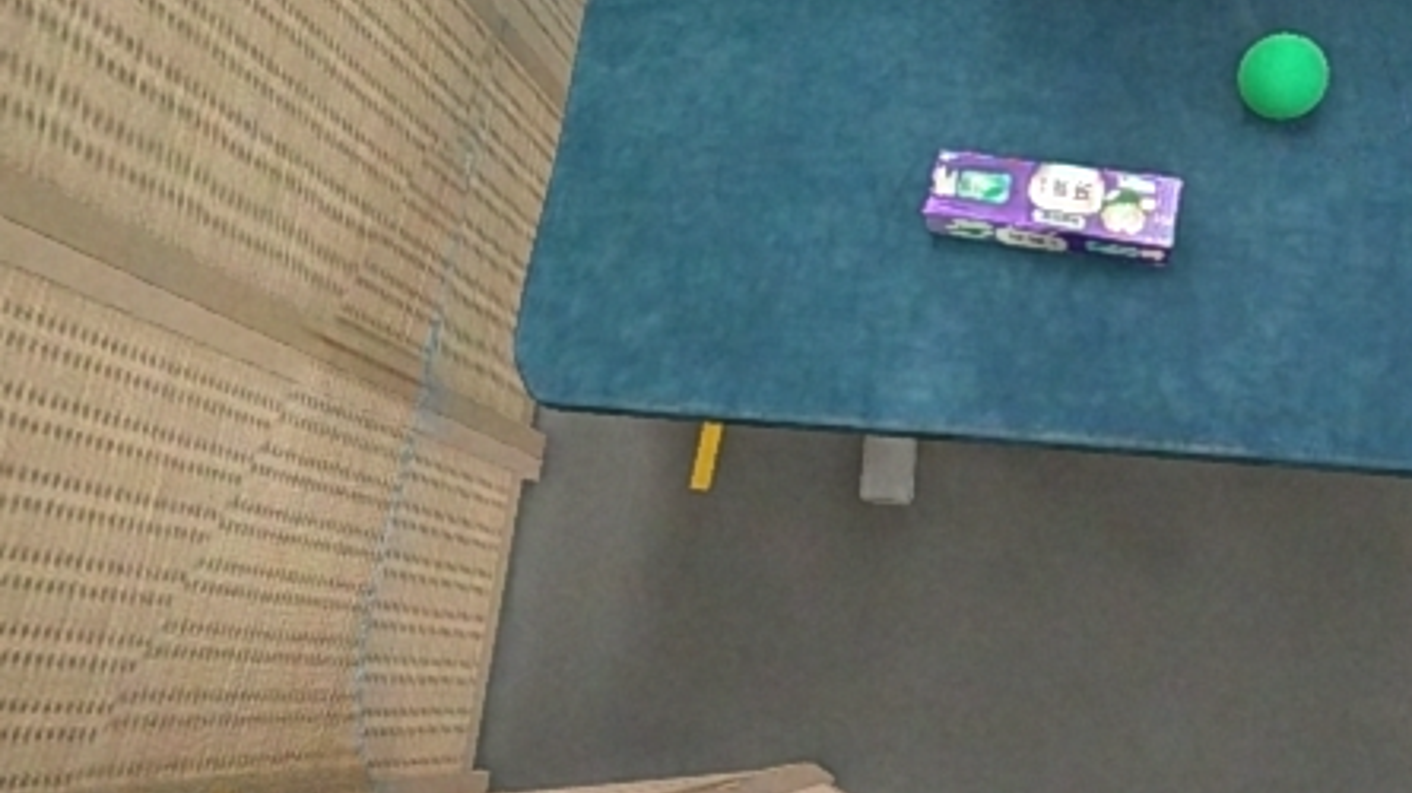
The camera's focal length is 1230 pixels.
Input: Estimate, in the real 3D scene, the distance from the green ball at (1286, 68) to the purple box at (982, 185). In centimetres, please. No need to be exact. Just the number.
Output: 24
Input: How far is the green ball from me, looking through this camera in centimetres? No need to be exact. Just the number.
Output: 91
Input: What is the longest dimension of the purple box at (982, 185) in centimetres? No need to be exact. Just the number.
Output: 18
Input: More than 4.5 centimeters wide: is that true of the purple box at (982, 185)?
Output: Yep
